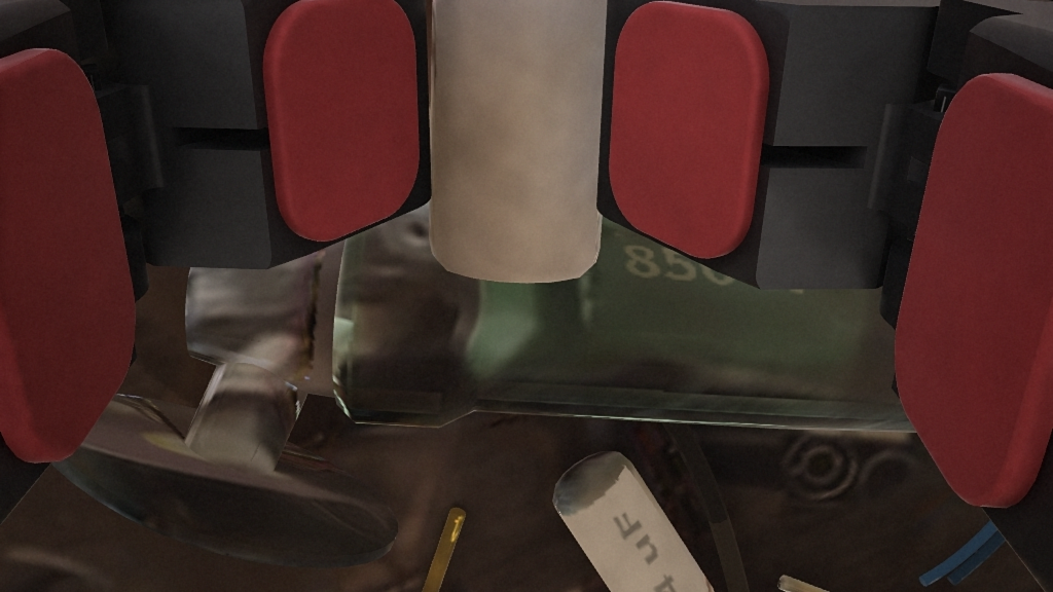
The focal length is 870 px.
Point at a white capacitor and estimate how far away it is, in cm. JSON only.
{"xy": [594, 492], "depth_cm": 26.1}
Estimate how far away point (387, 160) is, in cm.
13.7
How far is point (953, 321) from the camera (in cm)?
7.8
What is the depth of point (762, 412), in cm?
23.0
